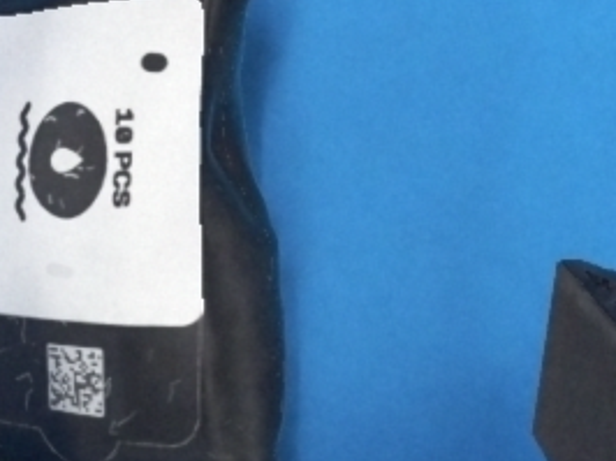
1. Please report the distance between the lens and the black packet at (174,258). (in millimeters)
181
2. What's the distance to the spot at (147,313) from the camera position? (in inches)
7.1
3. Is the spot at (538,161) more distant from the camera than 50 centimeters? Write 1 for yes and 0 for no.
0
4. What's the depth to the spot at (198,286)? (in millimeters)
182
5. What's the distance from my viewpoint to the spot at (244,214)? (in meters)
0.190
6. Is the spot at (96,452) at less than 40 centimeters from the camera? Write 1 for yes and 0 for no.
1
